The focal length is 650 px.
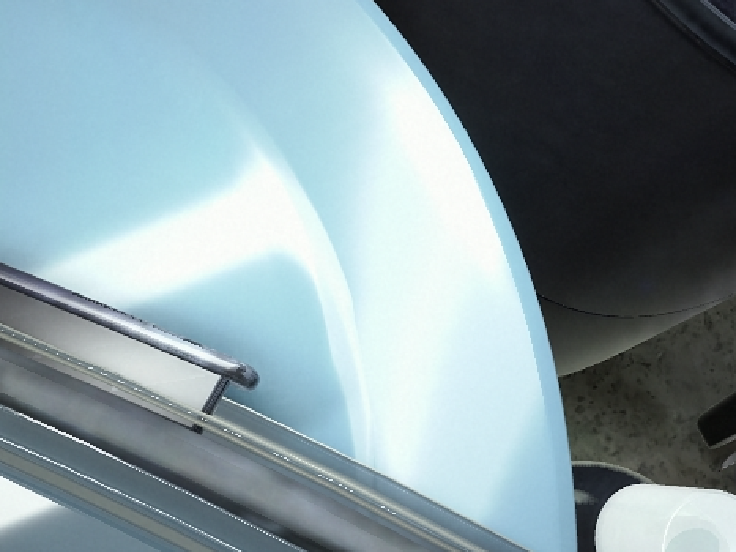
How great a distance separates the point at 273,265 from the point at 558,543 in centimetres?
5.5

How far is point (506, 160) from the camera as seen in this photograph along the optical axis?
0.636 ft

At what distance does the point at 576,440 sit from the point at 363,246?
32.6cm

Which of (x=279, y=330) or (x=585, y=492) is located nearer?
(x=279, y=330)

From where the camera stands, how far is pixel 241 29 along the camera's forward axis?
0.346 feet

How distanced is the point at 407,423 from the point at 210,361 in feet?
0.093

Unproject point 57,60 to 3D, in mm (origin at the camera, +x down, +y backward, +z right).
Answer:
(-34, -107, -49)

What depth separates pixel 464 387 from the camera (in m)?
0.087

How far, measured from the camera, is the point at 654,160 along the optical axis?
0.151 meters

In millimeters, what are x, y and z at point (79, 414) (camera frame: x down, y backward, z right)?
(16, -75, -32)

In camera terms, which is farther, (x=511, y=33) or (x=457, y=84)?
(x=457, y=84)

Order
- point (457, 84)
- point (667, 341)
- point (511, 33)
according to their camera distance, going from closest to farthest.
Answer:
point (511, 33) < point (457, 84) < point (667, 341)

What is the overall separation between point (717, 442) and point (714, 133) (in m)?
0.257

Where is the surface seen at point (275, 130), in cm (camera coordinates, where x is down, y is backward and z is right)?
(-2.3, -10.4, -1.4)

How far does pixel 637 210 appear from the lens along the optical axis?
169 mm

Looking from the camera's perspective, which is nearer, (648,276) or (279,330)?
(279,330)

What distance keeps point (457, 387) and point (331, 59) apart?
54 millimetres

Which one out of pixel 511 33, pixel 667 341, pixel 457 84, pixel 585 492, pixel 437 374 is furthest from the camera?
pixel 667 341

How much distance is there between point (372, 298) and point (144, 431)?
3.6cm

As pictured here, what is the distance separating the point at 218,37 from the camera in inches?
4.19

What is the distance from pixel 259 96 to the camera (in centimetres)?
10.5

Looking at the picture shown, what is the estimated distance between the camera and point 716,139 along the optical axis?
136 millimetres

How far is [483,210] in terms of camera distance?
3.61 inches
